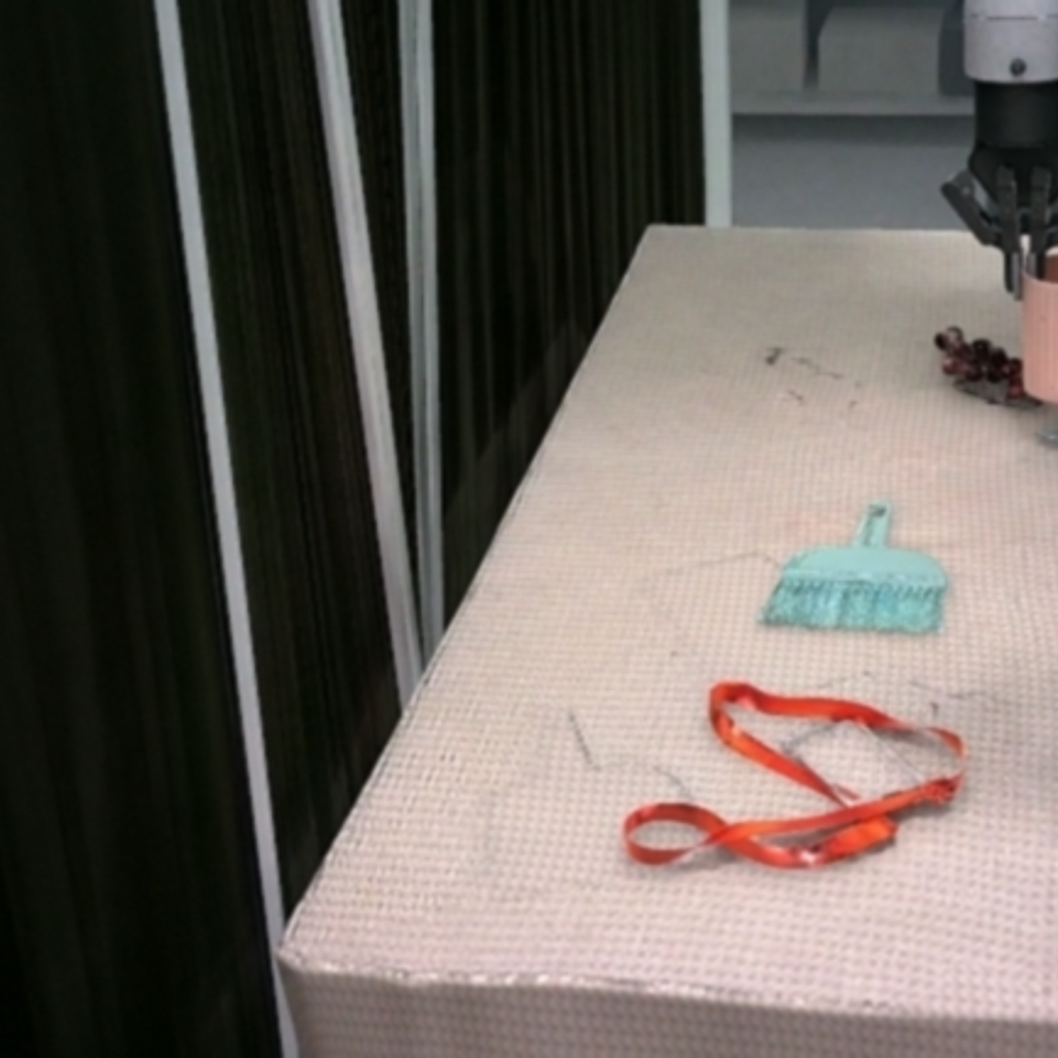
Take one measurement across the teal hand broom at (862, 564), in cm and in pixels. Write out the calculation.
True span ≈ 11.0 cm
Edges: (786, 561), (942, 568)
Span in pixels = √((942 − 786)² + (568 − 561)²) = 156 px
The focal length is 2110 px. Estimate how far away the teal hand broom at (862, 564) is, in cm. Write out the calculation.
Distance = focal length × true span ÷ span in pixels = 2110 × 11.0 ÷ 156 = 148.8 cm
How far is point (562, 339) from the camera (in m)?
2.367
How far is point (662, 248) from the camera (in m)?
2.113
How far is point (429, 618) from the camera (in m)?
2.275
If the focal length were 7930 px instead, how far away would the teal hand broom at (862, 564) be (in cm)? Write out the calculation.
Distance = focal length × true span ÷ span in pixels = 7930 × 11.0 ÷ 156 = 559.2 cm
